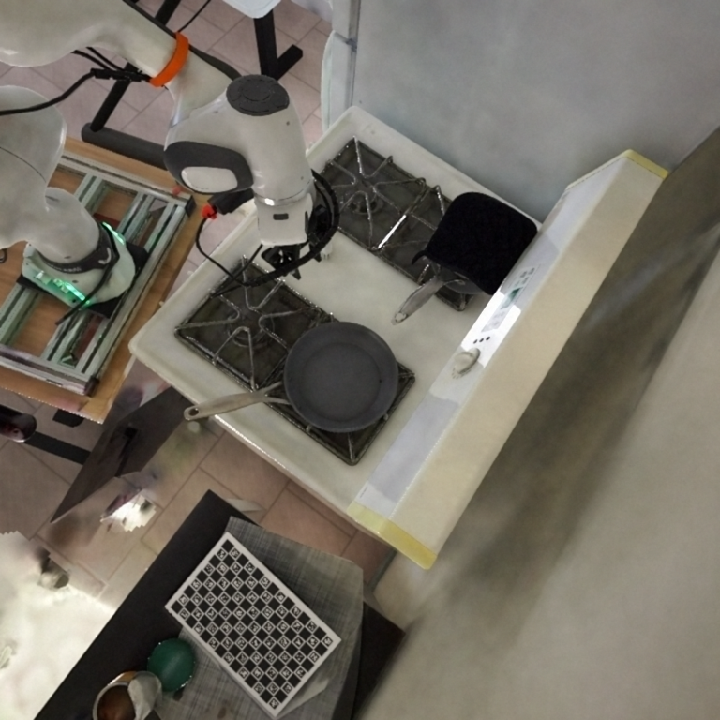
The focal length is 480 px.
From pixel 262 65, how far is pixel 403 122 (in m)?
1.404

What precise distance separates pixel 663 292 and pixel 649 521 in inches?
22.49

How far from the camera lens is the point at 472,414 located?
67.2 centimetres

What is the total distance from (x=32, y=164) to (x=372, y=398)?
0.647 m

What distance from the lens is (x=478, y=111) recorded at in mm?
993

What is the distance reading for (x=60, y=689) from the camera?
2.984 ft

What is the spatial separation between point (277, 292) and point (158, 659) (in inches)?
29.73

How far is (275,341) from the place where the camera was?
99.1cm

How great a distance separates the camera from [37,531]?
5.428 ft

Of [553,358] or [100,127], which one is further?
[100,127]

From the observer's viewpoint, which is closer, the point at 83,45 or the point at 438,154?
the point at 83,45

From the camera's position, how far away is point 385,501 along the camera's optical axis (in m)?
0.666

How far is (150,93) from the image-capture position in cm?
221.6

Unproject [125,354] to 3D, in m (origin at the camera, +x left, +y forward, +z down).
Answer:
(0.508, 1.048, -0.011)

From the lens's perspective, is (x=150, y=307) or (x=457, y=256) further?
(x=150, y=307)

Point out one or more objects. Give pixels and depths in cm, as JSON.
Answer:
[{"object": "black saucepan", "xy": [464, 284], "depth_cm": 93.4}, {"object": "burner grate", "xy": [246, 289], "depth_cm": 95.9}, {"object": "grey frying pan", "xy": [343, 364], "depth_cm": 92.3}, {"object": "black pot holder", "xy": [477, 224], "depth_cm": 88.8}, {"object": "checkered calibration board", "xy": [256, 646], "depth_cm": 92.9}]

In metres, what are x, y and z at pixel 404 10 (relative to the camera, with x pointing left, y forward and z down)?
(-0.084, 0.914, -0.659)

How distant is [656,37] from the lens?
0.708 m
